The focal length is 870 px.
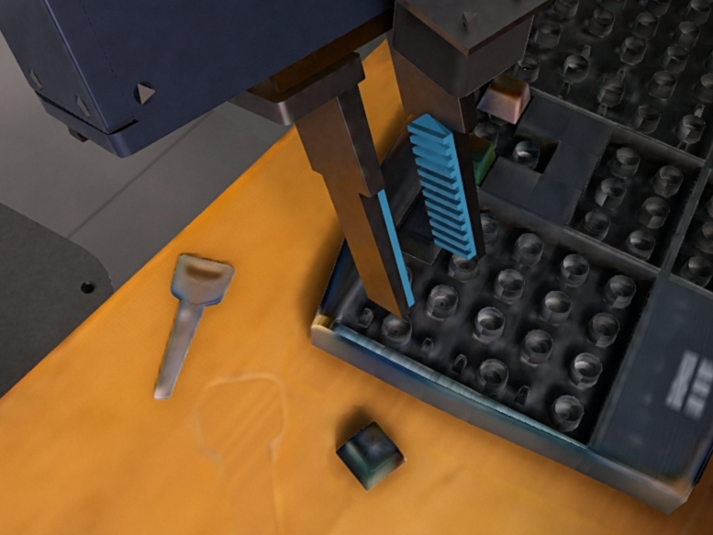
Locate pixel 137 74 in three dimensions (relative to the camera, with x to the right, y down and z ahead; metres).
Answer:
(-0.043, -0.038, 0.173)

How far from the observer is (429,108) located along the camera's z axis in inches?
10.06

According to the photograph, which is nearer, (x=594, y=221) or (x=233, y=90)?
(x=233, y=90)

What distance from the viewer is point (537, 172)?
34.7 centimetres

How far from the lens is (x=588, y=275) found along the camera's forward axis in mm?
333

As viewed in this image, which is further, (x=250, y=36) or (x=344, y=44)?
(x=344, y=44)

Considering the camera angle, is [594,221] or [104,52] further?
[594,221]

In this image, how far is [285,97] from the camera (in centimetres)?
20.1

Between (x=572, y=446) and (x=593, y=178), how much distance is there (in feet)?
0.412

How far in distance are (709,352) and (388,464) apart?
0.401 feet

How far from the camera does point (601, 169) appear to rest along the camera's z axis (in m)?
0.363

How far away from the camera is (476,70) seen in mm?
191

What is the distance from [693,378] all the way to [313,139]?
0.530ft

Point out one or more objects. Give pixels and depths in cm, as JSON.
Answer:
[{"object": "single black keycap", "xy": [365, 457], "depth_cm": 29.0}, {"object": "key", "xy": [201, 274], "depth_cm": 33.4}]

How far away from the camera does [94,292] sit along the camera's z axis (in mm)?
756

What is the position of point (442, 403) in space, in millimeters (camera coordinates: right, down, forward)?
(30, 48, 302)

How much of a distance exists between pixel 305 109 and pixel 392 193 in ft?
0.460

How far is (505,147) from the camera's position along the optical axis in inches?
14.43
